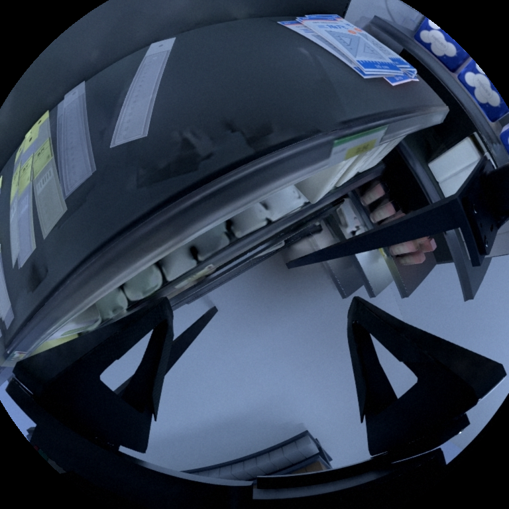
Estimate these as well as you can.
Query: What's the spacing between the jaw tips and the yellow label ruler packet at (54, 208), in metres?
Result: 0.204
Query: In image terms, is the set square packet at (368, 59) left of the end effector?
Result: no
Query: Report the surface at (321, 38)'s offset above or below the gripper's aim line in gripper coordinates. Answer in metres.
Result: 0.271 up
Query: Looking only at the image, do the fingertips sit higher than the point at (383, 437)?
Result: yes
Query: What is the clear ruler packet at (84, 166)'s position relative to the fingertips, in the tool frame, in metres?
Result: 0.156 left / 0.080 up / 0.071 forward
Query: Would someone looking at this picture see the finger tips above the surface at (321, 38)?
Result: no
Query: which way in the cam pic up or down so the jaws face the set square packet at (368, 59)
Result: up
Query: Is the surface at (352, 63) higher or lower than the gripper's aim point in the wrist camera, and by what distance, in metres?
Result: 0.214 up
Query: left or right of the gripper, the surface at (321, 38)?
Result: right
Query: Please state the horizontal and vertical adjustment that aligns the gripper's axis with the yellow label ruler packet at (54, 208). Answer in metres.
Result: 0.191 left / 0.051 up
